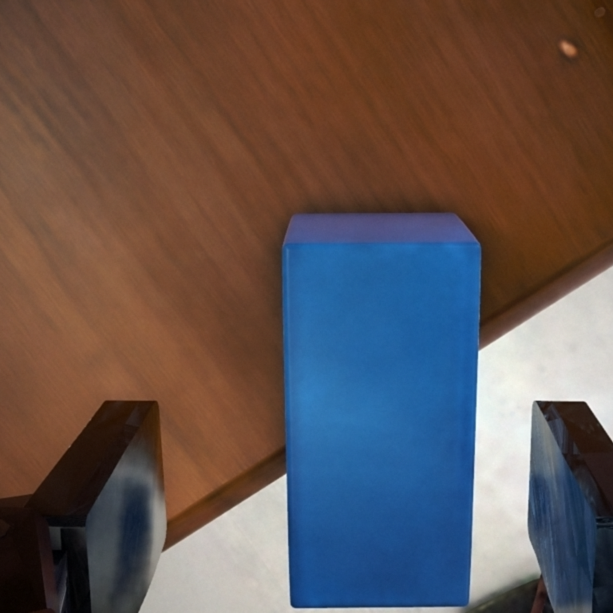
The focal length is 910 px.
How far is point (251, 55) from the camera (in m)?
0.154
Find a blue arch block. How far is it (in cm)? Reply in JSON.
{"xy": [357, 375], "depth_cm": 13.7}
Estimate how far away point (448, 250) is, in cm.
13.2
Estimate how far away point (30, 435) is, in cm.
17.2
